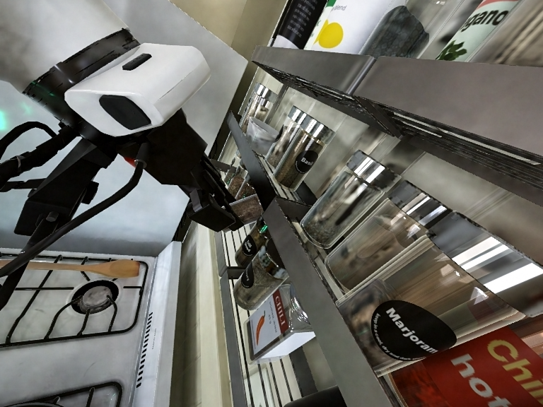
When you look at this picture and think about how far things are from the camera, which would you say is nearer, the chilli spice container located at (278, 321) or the surface at (5, 125)? The chilli spice container located at (278, 321)
Which is nearer to us in this shot, the wooden spatula located at (124, 268) or the glass spice jar located at (334, 216)? The glass spice jar
which one is more distant the marjoram jar located at (438, 318) or the stove grate located at (141, 290) The stove grate
Let me check the distance from the wooden spatula located at (124, 268) to the stove grate located at (141, 290). In centimetres, please. Roughly is fine. Roughly 9 cm
Which object lies further away from the lens, the surface at (538, 109) or the surface at (234, 91)? The surface at (234, 91)
The surface at (129, 52) and the surface at (326, 70): how much farther off is the second one (centimetres)? Roughly is fine. Roughly 3 cm
